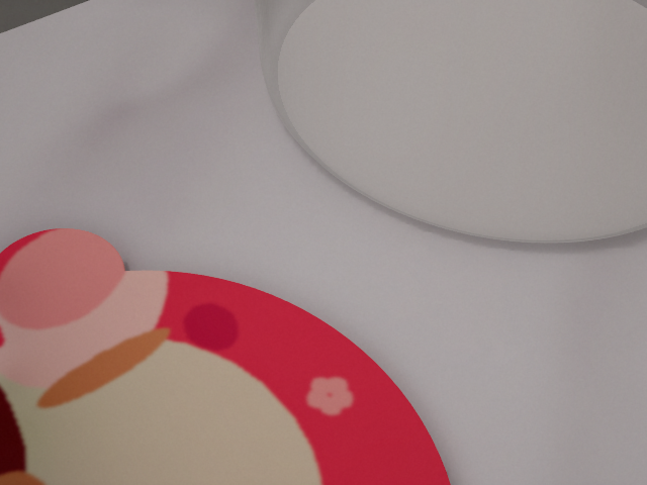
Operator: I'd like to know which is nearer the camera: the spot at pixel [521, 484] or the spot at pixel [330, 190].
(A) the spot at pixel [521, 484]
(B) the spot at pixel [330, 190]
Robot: A
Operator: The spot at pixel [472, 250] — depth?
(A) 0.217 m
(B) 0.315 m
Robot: A
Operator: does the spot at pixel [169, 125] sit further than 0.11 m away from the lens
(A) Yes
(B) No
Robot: A
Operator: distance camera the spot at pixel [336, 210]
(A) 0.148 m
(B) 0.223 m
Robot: B
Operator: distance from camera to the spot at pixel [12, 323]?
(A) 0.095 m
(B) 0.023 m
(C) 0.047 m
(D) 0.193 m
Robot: D
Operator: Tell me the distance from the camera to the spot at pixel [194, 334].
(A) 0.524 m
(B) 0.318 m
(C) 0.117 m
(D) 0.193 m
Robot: D
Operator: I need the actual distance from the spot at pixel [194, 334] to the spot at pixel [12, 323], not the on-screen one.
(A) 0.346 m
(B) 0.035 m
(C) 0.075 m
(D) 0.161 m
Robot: B
